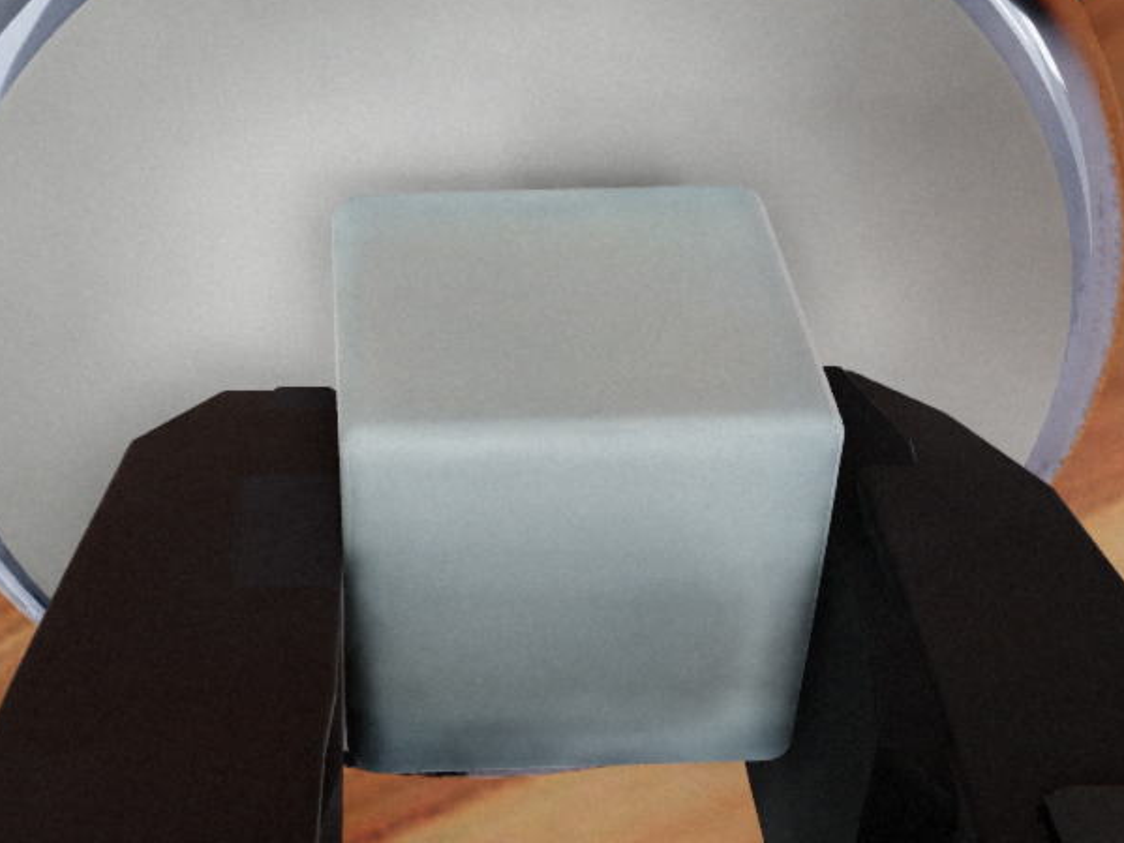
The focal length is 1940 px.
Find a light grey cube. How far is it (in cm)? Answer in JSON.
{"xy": [657, 408], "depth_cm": 9.4}
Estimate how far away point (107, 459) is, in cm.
13.9
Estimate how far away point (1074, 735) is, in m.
0.085
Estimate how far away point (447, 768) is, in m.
0.106
